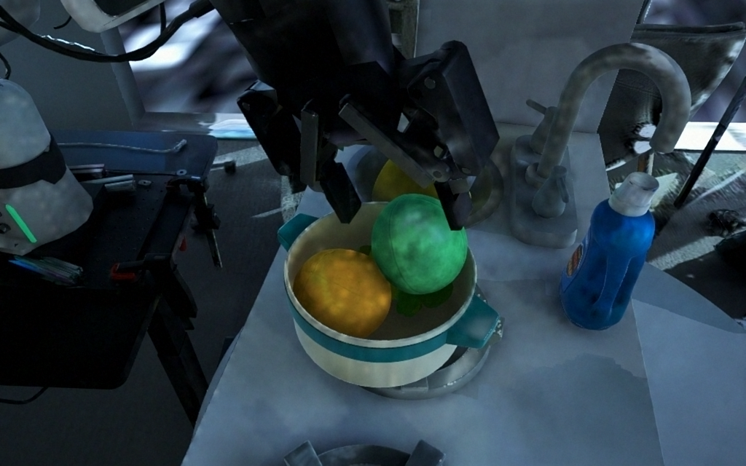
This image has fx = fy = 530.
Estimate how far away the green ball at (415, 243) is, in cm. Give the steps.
Real span ≈ 6.3 cm
Opposite edges: (383, 208), (451, 281)
Apparent span = √((451 − 383)² + (281 − 208)²) = 100 px
Depth = focal length × real span ÷ apparent span = 530 × 6.3 ÷ 100 = 33.4 cm
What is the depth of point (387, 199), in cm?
54.4
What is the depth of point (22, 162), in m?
0.769
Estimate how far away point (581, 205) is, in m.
0.516
